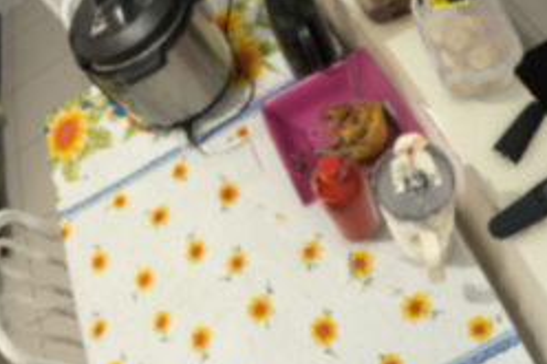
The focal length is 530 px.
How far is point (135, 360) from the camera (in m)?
0.93
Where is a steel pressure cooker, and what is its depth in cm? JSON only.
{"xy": [179, 84], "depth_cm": 104.2}
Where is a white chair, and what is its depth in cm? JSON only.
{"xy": [20, 360], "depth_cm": 86.3}
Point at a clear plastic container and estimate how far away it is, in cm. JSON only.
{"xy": [497, 49], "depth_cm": 69.4}
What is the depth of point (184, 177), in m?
1.09
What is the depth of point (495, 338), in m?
0.72
